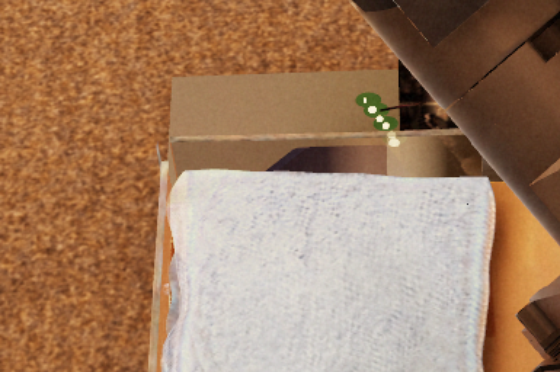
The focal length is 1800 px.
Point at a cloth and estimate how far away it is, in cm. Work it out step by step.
Position in the image: (374, 334)
Opposite edges: (170, 309), (487, 316)
Apparent size = sqrt((487 - 170)**2 + (316 - 309)**2) = 317 px
Physical size ~ 10.3 cm
Distance = focal length * physical size / apparent size = 1800 * 10.3 / 317 = 58.5 cm
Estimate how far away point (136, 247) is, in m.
1.26
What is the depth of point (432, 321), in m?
0.57
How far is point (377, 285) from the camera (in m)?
0.58
